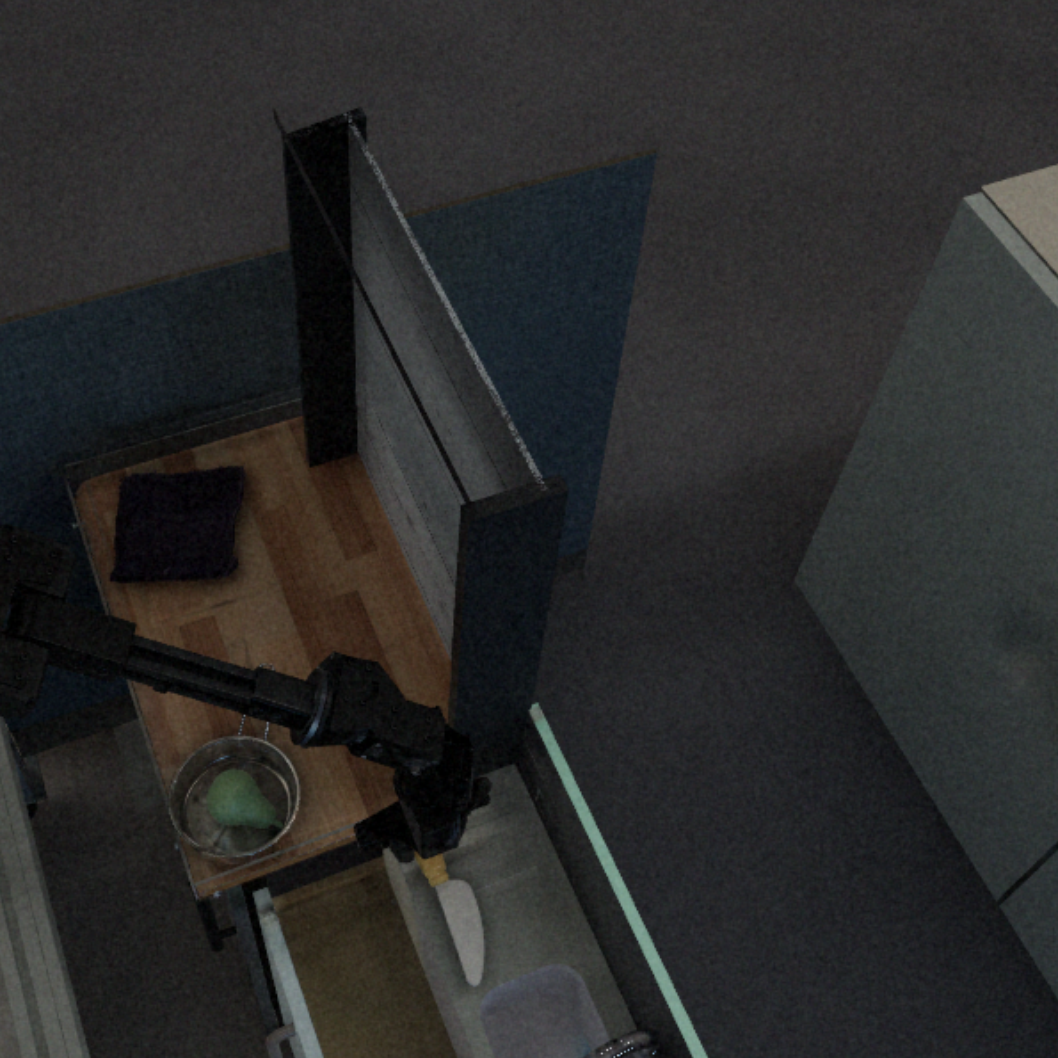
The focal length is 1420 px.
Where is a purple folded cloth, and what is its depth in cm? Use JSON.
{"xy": [150, 512], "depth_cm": 121.9}
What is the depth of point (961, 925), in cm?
156.2
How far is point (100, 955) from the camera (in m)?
1.509
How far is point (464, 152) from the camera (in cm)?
227.0
